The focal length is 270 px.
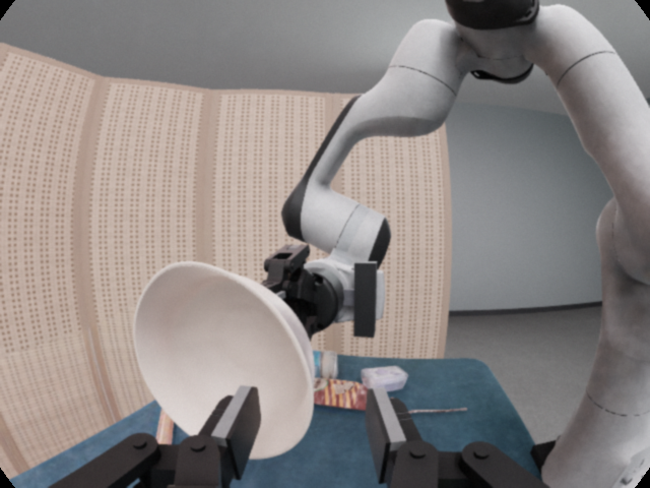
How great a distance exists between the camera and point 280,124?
3.397ft

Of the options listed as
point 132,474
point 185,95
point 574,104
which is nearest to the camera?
point 132,474

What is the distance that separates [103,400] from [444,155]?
68.42 inches

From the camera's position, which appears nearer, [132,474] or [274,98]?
[132,474]

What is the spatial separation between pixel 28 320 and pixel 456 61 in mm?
1234

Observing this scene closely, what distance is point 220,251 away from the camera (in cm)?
100.5

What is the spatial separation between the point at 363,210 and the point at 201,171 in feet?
2.683

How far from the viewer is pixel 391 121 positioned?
33.2cm

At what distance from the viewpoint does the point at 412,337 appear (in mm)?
1088

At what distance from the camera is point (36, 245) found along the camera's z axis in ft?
1.682

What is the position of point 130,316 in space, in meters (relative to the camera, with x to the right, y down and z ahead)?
(-0.720, 0.269, 0.803)

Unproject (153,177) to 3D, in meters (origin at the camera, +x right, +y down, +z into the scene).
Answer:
(-0.638, -0.248, 0.854)

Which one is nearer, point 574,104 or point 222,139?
point 574,104

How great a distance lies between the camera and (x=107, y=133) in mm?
718

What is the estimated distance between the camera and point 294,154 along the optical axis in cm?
105.1

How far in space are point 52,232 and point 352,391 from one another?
3.329 feet

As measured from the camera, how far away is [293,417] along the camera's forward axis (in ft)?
0.456
